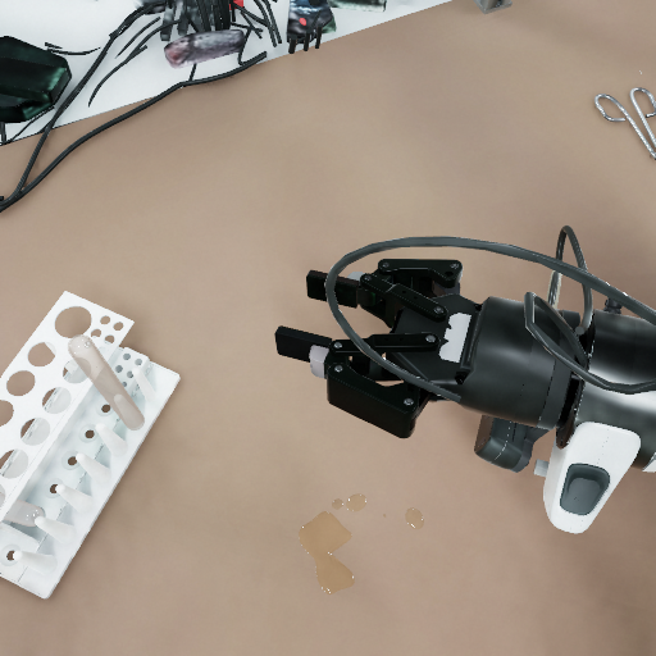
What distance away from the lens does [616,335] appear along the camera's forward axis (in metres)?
0.37

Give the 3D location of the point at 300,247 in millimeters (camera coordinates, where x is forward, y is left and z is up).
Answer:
(713, 30, 88)

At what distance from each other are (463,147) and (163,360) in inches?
17.05

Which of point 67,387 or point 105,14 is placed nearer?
point 67,387

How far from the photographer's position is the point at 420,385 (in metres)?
0.38

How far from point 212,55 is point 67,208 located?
278 millimetres

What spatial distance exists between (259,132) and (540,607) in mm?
588

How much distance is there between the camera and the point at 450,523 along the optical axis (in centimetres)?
59.2

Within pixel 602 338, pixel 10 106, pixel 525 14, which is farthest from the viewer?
pixel 525 14

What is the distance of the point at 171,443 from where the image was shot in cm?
61.2

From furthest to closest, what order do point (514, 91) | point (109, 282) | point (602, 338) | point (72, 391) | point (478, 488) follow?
point (514, 91) > point (109, 282) > point (478, 488) > point (72, 391) > point (602, 338)

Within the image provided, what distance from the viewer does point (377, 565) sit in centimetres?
57.3

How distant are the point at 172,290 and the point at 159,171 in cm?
15.9

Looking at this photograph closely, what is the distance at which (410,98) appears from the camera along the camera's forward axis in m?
0.82

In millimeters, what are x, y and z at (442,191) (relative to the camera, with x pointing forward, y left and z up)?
(755, -133, 158)

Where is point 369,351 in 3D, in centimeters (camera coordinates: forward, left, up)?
(36.5, -2.3, -1.3)

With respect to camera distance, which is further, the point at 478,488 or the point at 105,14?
the point at 105,14

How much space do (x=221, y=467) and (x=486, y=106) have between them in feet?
1.79

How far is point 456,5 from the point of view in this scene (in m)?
0.89

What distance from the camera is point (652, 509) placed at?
0.60 m

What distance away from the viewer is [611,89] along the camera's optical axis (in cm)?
83.8

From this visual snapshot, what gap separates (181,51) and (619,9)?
603mm

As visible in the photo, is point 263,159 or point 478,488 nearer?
point 478,488
